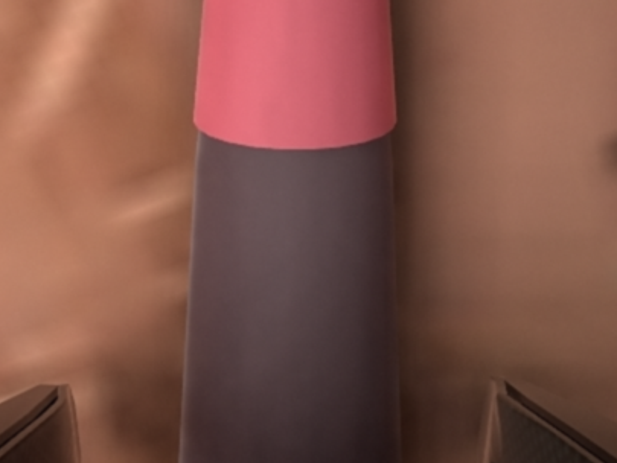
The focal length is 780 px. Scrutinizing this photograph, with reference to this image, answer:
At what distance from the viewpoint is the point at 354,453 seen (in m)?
0.082

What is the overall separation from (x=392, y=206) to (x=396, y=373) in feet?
0.065

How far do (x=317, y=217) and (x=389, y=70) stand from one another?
1.5 cm

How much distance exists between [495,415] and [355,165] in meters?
0.038

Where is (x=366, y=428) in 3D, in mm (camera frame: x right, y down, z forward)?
(6, 21, 82)

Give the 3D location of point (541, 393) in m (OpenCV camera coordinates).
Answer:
(0.027, 0.019, 0.092)

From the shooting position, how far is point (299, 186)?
71 millimetres

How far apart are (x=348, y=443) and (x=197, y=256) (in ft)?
0.082

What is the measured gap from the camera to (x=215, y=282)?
0.252 feet

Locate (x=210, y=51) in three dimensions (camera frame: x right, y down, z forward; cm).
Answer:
(-0.9, -1.6, 7.0)

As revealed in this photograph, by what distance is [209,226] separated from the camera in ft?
0.249

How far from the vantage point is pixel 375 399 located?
0.082 meters

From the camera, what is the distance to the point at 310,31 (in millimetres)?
66

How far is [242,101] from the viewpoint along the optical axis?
0.069 meters

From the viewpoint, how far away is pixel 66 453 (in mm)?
88

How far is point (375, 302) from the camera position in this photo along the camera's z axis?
0.078 metres

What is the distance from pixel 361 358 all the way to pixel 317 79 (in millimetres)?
29
